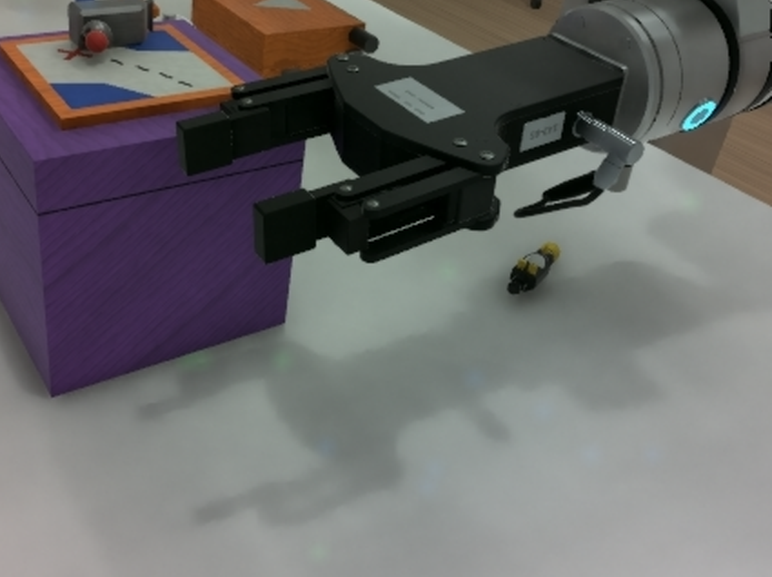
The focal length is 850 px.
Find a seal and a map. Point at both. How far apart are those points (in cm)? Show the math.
Seal: at (137, 15), depth ≈ 36.4 cm
Map: at (166, 69), depth ≈ 35.3 cm
Gap across the image ≈ 2.9 cm
Depth gap = 36.4 - 35.3 = 1.1 cm
Total distance = √(gap across the image² + depth gap²) = √(2.9² + 1.1²) = 3.1 cm
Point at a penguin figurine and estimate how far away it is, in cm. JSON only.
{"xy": [527, 280], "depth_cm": 44.0}
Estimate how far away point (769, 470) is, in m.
0.355
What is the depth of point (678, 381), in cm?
39.8
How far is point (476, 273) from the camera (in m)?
0.458
